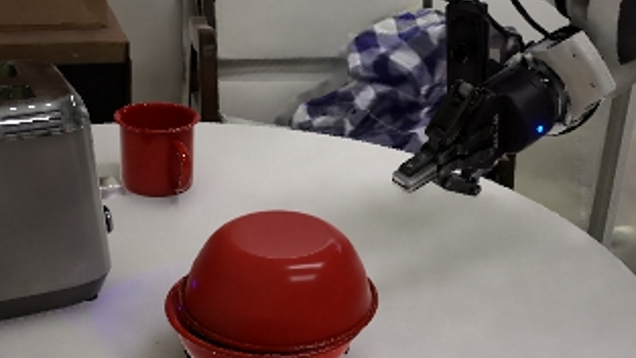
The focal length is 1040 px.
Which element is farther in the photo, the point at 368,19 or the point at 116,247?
the point at 368,19

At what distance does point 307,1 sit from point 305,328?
4.353 ft

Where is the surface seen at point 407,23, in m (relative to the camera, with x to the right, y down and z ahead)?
(0.174, -0.303, 2.028)

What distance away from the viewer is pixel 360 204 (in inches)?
46.21

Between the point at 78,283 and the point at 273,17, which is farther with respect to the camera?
the point at 273,17

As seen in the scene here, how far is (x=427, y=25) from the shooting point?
2030mm

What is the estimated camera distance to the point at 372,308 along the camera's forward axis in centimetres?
83.6

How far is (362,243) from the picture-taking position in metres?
1.09

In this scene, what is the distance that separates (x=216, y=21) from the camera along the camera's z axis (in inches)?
77.98

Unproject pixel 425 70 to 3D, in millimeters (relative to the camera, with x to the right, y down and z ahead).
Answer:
(205, -206, 1974)

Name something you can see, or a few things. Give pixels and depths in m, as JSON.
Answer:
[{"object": "red bowl", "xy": [318, 273], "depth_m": 0.792}, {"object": "red mug", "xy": [151, 125], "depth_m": 1.204}]

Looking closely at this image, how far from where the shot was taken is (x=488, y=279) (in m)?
1.03

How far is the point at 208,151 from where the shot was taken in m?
1.29

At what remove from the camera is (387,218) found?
45.02 inches

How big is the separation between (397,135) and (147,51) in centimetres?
60.5

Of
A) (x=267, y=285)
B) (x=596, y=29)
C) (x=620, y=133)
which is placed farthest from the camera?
(x=620, y=133)

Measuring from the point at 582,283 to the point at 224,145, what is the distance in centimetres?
49.7

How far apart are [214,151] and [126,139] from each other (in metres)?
0.17
